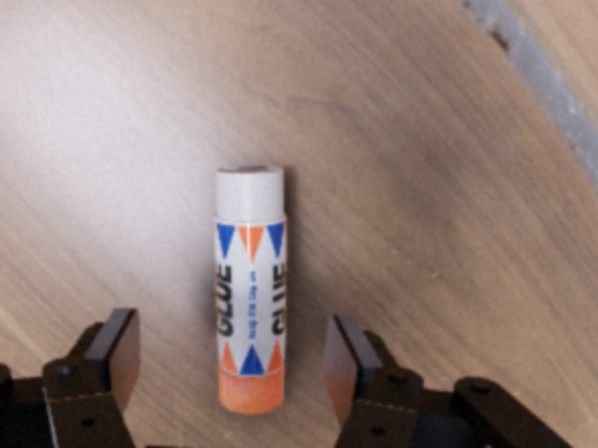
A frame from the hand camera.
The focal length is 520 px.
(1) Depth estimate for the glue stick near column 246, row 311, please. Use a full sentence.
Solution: The glue stick near column 246, row 311 sits 19 cm from the camera.
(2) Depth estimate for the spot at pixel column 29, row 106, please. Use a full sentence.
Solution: The spot at pixel column 29, row 106 sits 19 cm from the camera.
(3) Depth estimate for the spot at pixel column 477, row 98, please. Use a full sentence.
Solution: The spot at pixel column 477, row 98 sits 21 cm from the camera.
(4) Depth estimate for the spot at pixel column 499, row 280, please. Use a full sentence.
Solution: The spot at pixel column 499, row 280 sits 23 cm from the camera.
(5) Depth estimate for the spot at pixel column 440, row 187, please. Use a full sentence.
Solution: The spot at pixel column 440, row 187 sits 21 cm from the camera.
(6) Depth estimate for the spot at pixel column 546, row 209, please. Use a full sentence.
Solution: The spot at pixel column 546, row 209 sits 22 cm from the camera.
